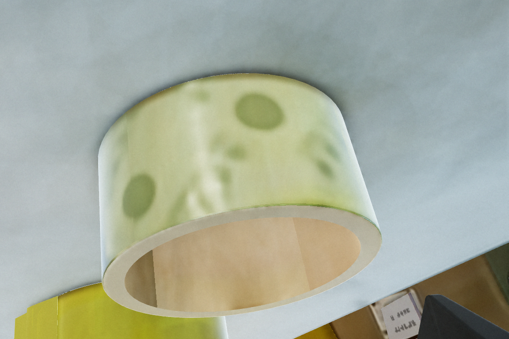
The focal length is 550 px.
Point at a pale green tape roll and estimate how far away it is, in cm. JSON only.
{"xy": [196, 179], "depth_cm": 14.5}
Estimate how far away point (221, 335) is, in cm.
30.2
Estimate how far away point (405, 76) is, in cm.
17.6
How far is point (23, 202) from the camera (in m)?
0.21
